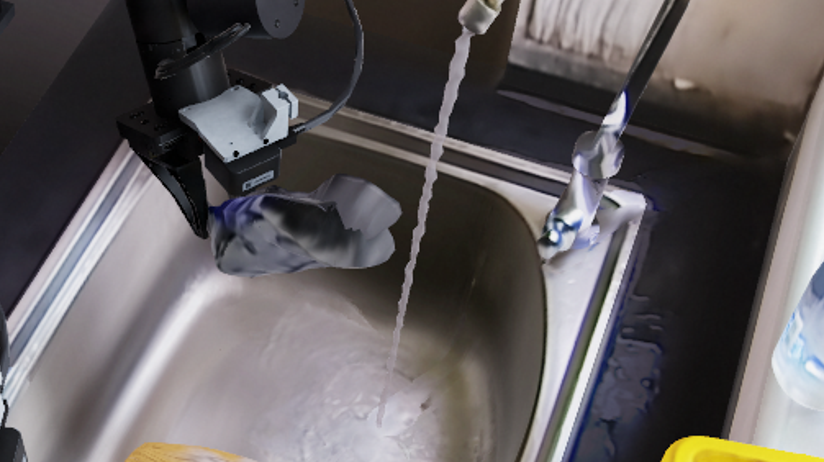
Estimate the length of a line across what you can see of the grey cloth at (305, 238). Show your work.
Actual size ≈ 5.7 cm
Opposite edges: (301, 191), (308, 268)
Size in pixels = √((308 − 301)² + (268 − 191)²) = 77 px
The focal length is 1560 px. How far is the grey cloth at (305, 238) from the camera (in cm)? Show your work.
Distance = focal length × actual size ÷ size in pixels = 1560 × 5.7 ÷ 77 = 115.5 cm
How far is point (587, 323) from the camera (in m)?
1.176
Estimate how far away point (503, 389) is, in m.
1.307
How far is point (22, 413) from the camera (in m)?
1.135
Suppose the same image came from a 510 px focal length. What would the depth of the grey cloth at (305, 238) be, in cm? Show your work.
Distance = focal length × actual size ÷ size in pixels = 510 × 5.7 ÷ 77 = 37.8 cm
